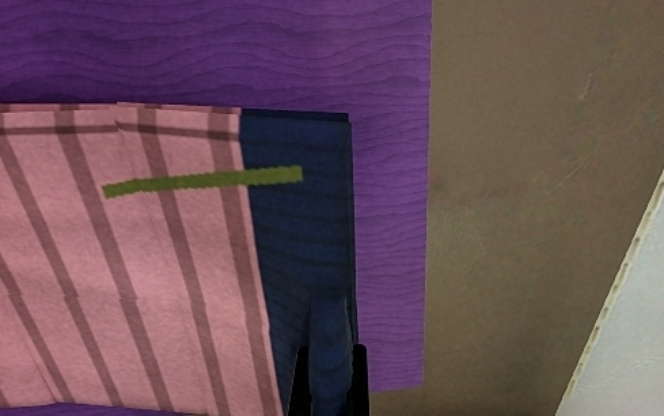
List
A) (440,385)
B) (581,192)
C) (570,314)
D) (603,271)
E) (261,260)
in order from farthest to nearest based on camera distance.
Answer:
(440,385), (570,314), (603,271), (581,192), (261,260)

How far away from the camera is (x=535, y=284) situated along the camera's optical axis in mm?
314

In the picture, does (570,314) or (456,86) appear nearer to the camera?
(456,86)

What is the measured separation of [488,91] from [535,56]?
0.038 meters

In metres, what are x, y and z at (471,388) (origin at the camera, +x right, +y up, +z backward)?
(0.147, -0.181, -0.381)

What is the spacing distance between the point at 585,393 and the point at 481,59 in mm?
394

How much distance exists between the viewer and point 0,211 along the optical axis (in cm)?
14.0

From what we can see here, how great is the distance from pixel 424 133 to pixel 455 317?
242mm

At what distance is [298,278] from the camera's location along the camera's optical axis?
0.108 meters

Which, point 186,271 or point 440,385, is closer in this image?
point 186,271

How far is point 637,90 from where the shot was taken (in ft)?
0.744

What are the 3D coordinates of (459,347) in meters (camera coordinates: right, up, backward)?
(0.125, -0.130, -0.350)

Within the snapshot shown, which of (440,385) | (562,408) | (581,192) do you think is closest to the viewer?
(581,192)

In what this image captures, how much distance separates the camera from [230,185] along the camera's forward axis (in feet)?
0.353

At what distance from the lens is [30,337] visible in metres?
0.176

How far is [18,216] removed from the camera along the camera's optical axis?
5.50 inches

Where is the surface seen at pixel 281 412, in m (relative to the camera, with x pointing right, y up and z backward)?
(-0.019, -0.082, -0.159)

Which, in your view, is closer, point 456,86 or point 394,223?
point 394,223

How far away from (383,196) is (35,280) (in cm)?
14.8

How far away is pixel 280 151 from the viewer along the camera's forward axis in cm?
9.4

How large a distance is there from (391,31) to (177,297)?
13.4 centimetres

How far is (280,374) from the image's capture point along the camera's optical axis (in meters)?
0.143
